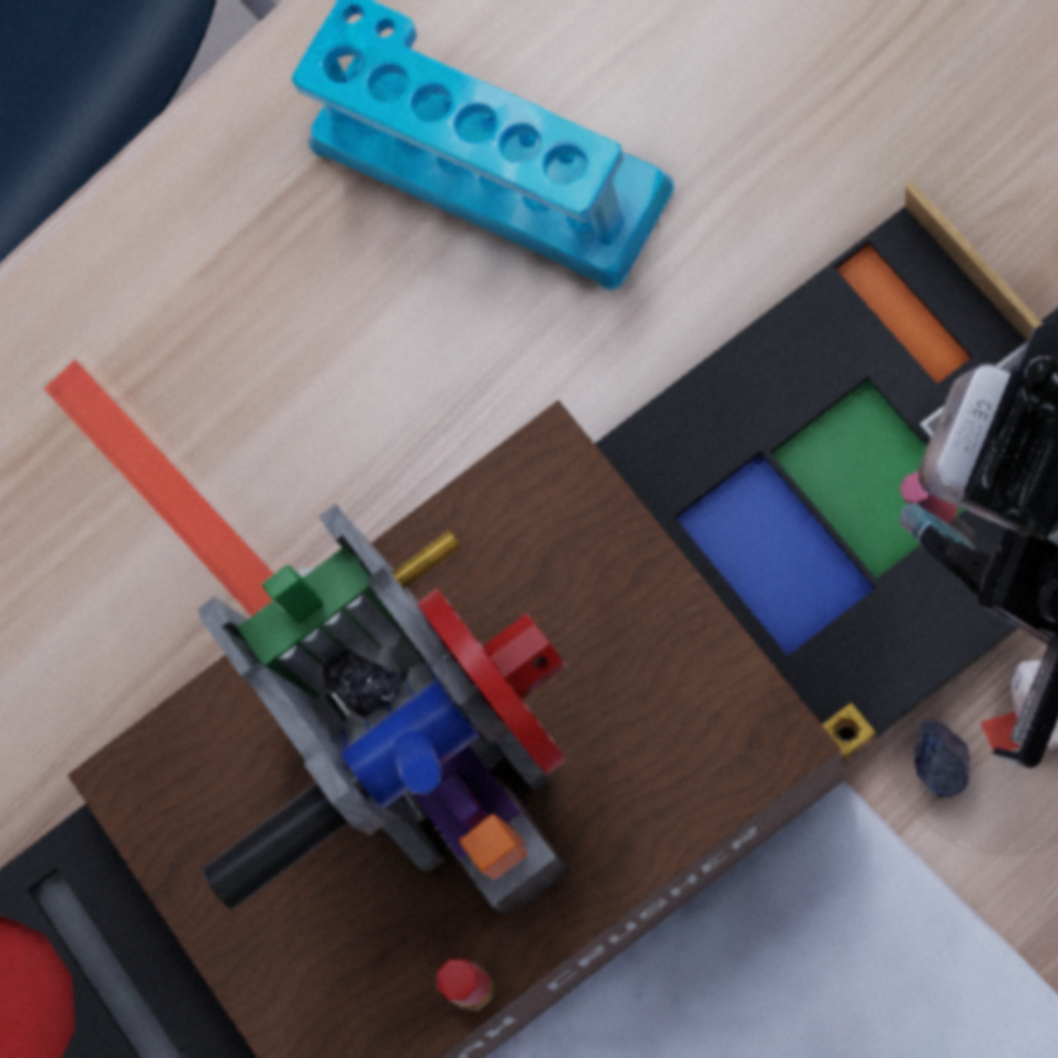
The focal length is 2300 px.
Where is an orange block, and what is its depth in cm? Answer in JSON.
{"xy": [495, 840], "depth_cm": 80.9}
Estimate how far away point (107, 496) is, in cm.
104.2
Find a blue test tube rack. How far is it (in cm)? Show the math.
Position in the image: (555, 197)
Endpoints: (305, 54), (646, 241)
Span in the image = √((646 − 305)² + (241 − 54)²) = 389 px
Real span ≈ 17.0 cm
Distance from the camera = focal length × real span ÷ span in the image = 2300 × 17.0 ÷ 389 = 100.5 cm
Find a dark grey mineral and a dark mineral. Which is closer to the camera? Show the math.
Dark grey mineral: at (355, 687), depth ≈ 83.8 cm
Dark mineral: at (946, 754), depth ≈ 92.2 cm
Compare the depths: 83.8 < 92.2
Closer to the camera: dark grey mineral
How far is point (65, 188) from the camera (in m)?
1.440
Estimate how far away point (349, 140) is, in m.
1.051
